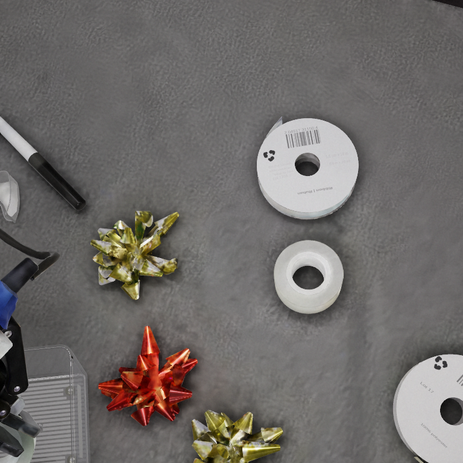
Operator: Quick one: is the clear tape roll at (x=326, y=265) under 3 inches wide?
Robot: yep
Operator: Judging by the image, how wide do you think the white ribbon spool at (x=342, y=162) is? A rough figure will do. Tell me briefly.
Robot: The white ribbon spool at (x=342, y=162): about 3 inches.
Operator: How far does the camera sit from the clear tape roll at (x=326, y=265)? A rough figure will do. Tell me briefly.
Robot: Looks like 22 inches.
Operator: Find the distance between the clear tape roll at (x=326, y=265) and the gold gift bow at (x=210, y=447). A rough figure will do. Answer in a sentence.
Robot: The distance is about 6 inches.
Operator: I want to know how far the white ribbon spool at (x=342, y=162) is from the red gift bow at (x=164, y=385). A rough figure will do. Tell me briefly.
Robot: Approximately 9 inches.
